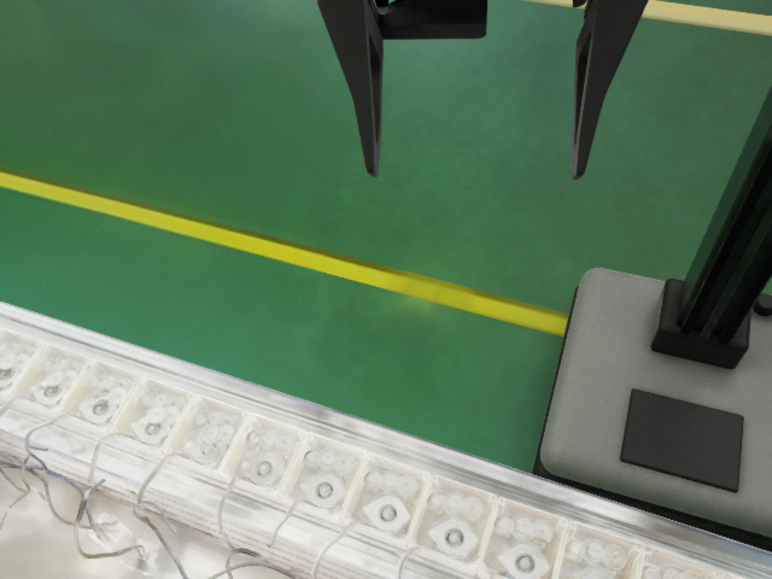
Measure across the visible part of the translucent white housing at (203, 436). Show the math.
Physical size ≈ 5.6 cm
Opposite edges: (192, 470), (217, 400)
Size in the image = √((217 − 192)² + (470 − 400)²) = 74 px
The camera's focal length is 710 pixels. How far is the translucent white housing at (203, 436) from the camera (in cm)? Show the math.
Distance = focal length × physical size ÷ size in the image = 710 × 5.6 ÷ 74 = 53.7 cm
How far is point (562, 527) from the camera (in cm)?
48.8
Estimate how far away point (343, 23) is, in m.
0.299
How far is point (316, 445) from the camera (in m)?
0.554
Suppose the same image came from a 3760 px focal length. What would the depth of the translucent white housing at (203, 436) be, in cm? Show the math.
Distance = focal length × physical size ÷ size in the image = 3760 × 5.6 ÷ 74 = 284.5 cm
